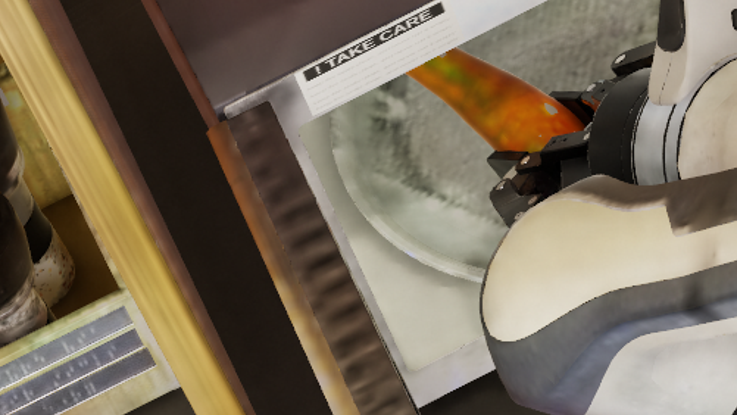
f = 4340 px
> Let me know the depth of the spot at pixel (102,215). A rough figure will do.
1.8 m
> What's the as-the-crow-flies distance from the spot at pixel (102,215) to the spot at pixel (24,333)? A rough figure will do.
0.3 m
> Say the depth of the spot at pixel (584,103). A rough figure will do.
2.0 m
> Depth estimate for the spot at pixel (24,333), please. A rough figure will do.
2.1 m
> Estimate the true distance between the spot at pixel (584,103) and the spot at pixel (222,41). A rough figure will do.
0.2 m
